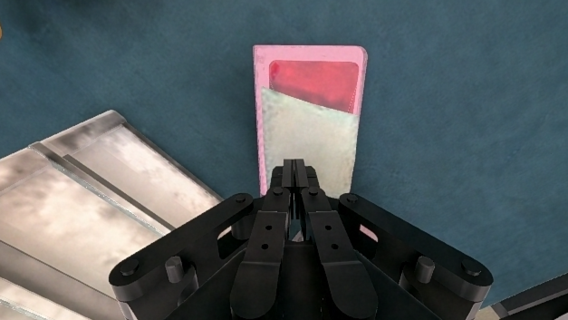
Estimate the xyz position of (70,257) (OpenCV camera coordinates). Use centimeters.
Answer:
(-10.2, 4.6, 11.4)

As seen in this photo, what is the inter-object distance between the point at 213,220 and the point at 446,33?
20.7 centimetres

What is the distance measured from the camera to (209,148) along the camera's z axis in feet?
0.68

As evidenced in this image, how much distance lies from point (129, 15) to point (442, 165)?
0.953 feet

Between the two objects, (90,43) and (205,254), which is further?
(90,43)

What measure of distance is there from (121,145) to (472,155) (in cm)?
30.5

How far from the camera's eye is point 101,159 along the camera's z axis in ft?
0.52

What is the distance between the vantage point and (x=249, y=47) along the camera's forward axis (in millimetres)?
170

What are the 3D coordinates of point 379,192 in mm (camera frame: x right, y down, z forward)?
(97, 32, 232)

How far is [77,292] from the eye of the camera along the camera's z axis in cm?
10.8

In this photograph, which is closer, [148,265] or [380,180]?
[148,265]

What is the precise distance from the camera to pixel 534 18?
6.40 inches

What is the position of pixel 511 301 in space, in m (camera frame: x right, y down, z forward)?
(0.326, 0.200, 0.335)

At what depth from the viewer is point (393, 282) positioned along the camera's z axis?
75 millimetres

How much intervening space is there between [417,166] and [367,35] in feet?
0.43

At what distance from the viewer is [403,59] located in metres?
0.17

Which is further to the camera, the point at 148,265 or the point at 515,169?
the point at 515,169

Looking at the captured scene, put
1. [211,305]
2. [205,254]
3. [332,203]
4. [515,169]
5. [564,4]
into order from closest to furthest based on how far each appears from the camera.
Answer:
[211,305] → [205,254] → [332,203] → [564,4] → [515,169]

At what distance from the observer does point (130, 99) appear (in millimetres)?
187

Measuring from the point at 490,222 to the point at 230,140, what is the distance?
292 millimetres

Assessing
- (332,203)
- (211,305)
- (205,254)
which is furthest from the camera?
(332,203)

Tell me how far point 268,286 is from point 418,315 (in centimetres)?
4.2

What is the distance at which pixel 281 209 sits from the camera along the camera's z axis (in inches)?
4.13
